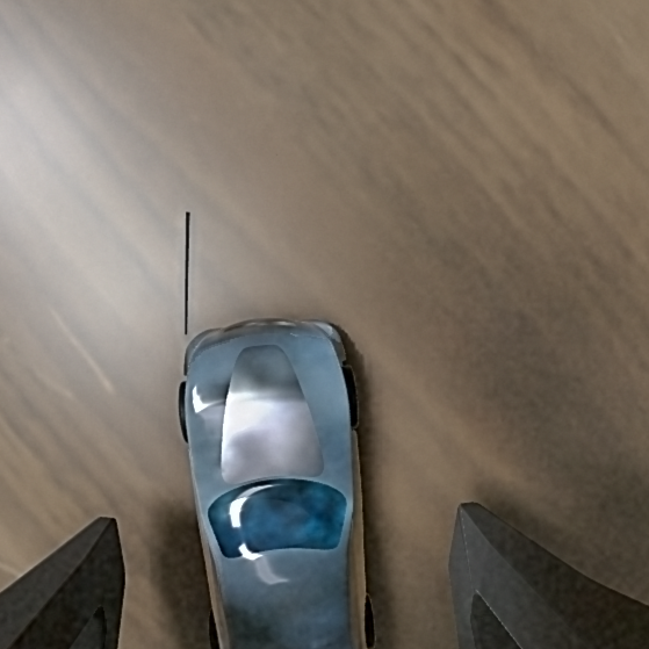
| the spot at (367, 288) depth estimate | 12.5 cm |
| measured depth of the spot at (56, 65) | 11.8 cm |
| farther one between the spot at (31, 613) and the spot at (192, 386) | The spot at (192, 386) |
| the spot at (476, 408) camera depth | 12.8 cm |
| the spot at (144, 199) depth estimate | 12.1 cm |
